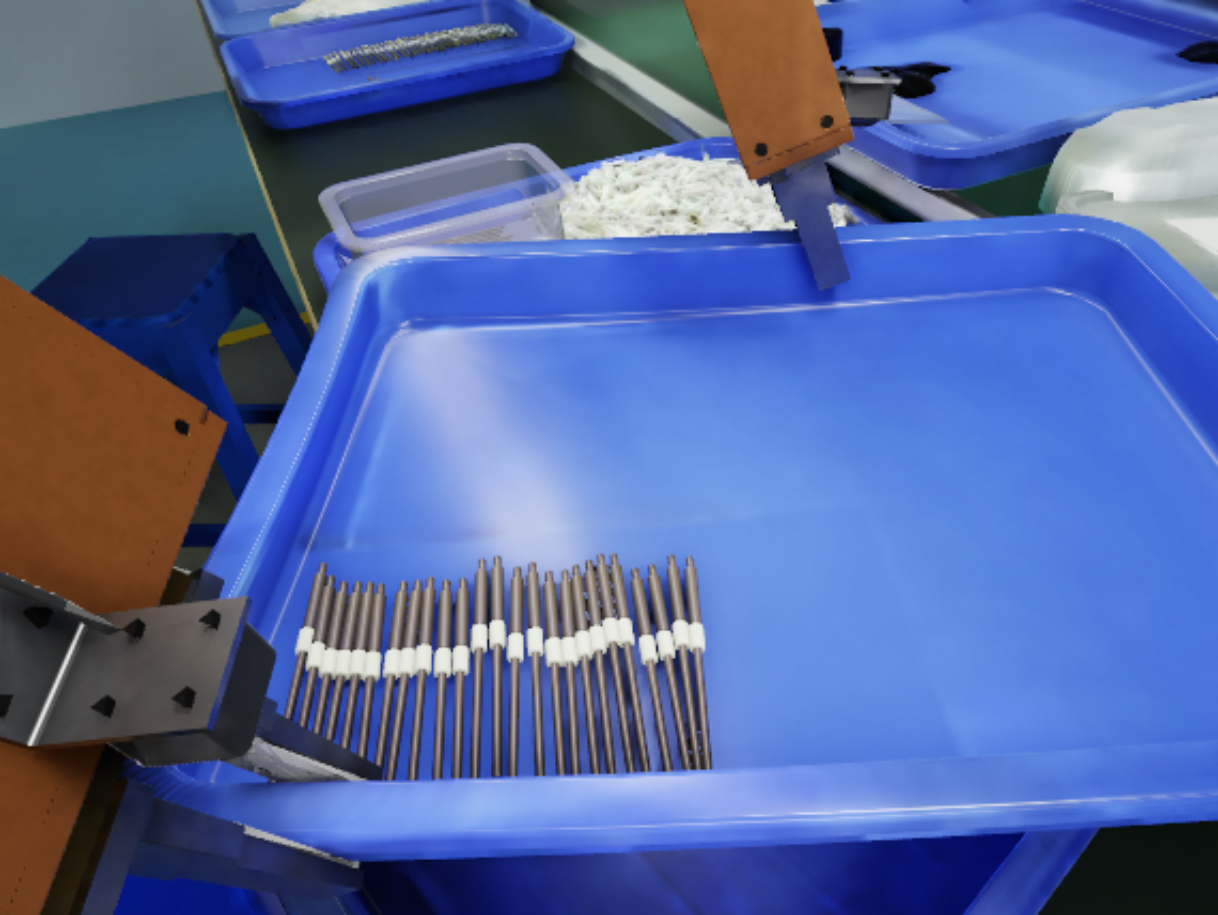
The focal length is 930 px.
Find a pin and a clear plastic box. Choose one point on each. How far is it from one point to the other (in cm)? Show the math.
Pin: at (496, 623), depth: about 31.5 cm
Clear plastic box: at (375, 193), depth: about 73.8 cm
Difference in the image plane: about 30.1 cm
Depth difference = 73.8 - 31.5 = 42.3 cm
Distance = sqrt(difference in the image plane^2 + depth difference^2) = sqrt(30.1^2 + 42.3^2) = 51.9 cm
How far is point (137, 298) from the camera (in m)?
1.320
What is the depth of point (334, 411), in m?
0.391
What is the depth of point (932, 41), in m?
0.921
